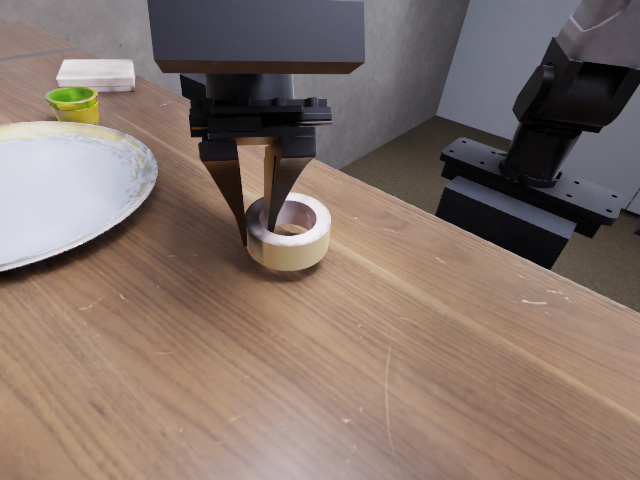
Range to the tape roll near (264, 246)? No need to be exact. Write numbers in words.

thirty centimetres

Give the range difference of the green cup near (84, 101) relative to the point at (358, 393). No need to be exact. Write numbers in words.

twenty-two centimetres

Distance of the point at (141, 124) from the lens? No need to be exact. Write numbers in words.

fifty-two centimetres

Judging from the image, how far is the tape roll near (264, 246) from the green cup near (84, 101)? No need to be exact. Write numbers in words.

thirty-four centimetres

